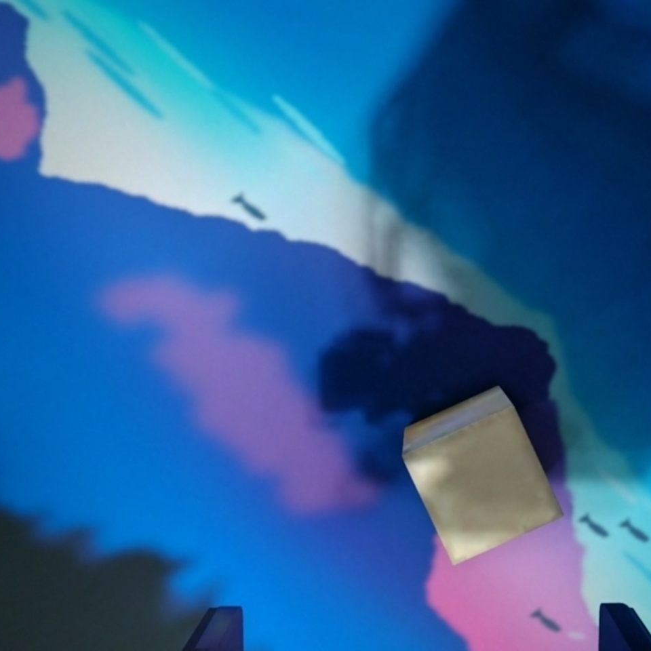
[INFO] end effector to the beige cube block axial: 0.096 m
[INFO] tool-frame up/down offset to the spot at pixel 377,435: Up by 0.012 m
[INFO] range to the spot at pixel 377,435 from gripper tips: 0.150 m
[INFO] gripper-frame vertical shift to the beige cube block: Up by 0.017 m
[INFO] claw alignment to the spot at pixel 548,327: Right by 0.063 m, up by 0.065 m
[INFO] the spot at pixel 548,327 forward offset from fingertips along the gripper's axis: 0.147 m
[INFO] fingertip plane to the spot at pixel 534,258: 0.147 m
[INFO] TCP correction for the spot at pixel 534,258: Right by 0.056 m, up by 0.098 m
